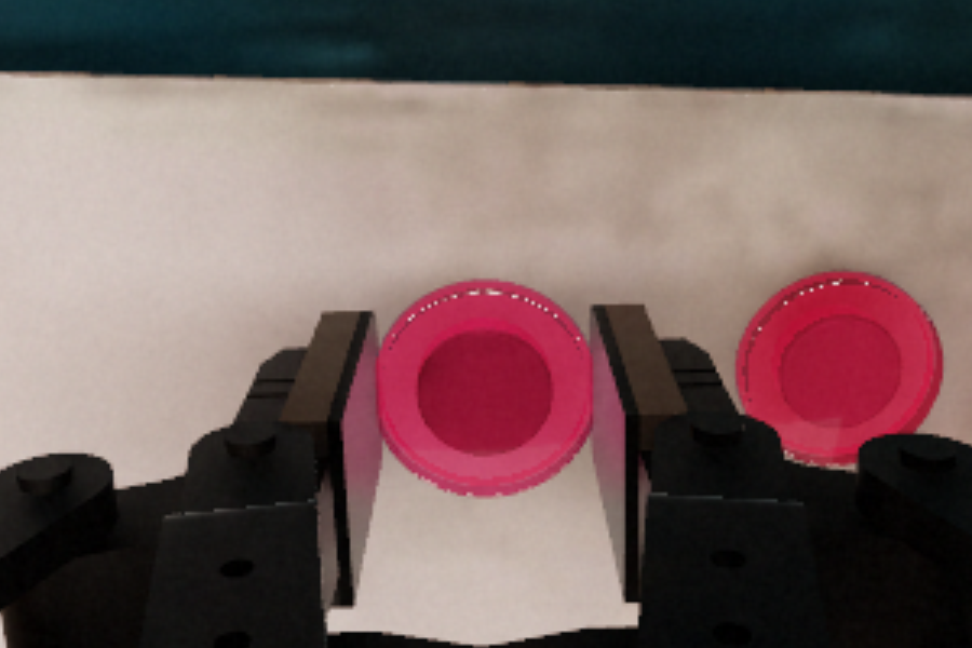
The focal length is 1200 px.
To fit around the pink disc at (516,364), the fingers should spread 0.028 metres.
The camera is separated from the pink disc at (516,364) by 0.154 metres.
